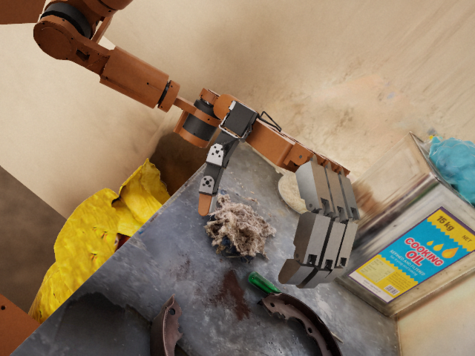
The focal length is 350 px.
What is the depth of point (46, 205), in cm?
146.5
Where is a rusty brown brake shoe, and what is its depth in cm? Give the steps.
Pixel: (158, 340)
Endpoints: (152, 324), (179, 324)
Apparent size = 179 − 152 = 27 px
True size ≈ 3.8 cm
Distance = focal length × true size ÷ apparent size = 350 × 3.8 ÷ 27 = 49.3 cm
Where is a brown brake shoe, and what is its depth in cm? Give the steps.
Pixel: (326, 341)
Endpoints: (268, 293), (341, 352)
Apparent size = √((341 − 268)² + (352 − 293)²) = 94 px
True size ≈ 16.7 cm
Distance = focal length × true size ÷ apparent size = 350 × 16.7 ÷ 94 = 62.2 cm
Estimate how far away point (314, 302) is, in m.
0.751
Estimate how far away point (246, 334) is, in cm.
58.9
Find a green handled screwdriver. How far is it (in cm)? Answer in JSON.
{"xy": [263, 282], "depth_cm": 66.7}
